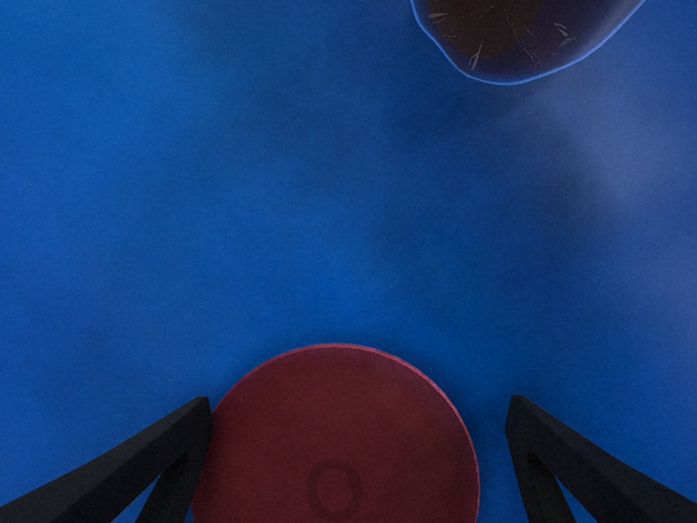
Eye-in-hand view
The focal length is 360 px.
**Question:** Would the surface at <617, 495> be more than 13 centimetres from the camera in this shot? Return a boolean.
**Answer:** False

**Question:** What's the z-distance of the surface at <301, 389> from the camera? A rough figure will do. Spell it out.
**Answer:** Eleven centimetres.

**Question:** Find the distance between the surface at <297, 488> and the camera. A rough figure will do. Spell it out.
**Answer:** Eleven centimetres.

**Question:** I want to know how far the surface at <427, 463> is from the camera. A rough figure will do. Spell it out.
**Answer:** Eleven centimetres.

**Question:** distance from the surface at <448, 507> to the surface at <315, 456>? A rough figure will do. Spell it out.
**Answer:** Four centimetres.

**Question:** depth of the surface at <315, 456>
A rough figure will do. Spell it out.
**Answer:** Eleven centimetres.

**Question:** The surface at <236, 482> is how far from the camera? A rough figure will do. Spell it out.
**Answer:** Eleven centimetres.

